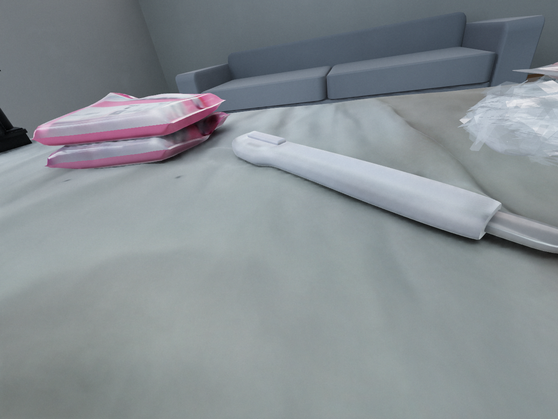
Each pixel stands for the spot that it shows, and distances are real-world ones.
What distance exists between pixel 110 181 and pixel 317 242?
0.131 metres

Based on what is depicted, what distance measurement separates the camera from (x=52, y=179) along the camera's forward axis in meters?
0.172

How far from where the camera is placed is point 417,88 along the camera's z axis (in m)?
1.432

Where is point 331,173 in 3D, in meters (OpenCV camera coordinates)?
(0.020, -0.014, 0.100)

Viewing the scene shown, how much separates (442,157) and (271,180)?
0.238ft

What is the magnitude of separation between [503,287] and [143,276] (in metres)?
0.094

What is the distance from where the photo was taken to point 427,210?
0.243 feet

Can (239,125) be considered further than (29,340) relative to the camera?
Yes

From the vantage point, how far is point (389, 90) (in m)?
1.469

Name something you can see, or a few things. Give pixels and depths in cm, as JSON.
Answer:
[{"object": "white utility knife", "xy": [478, 221], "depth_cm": 6.6}, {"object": "crumpled plastic wrapper", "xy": [532, 126], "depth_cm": 9.8}, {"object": "pink snack pack", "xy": [118, 120], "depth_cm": 15.6}]

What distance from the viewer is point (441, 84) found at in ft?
4.572

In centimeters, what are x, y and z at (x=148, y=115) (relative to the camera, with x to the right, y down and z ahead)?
(-7.5, -5.4, 14.9)

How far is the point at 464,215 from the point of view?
0.068m

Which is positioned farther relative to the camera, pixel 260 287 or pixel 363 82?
pixel 363 82

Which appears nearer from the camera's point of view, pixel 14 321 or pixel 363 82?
pixel 14 321

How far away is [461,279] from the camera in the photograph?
6.4cm

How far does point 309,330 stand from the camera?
0.183 ft

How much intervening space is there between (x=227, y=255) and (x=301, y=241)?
0.076 feet
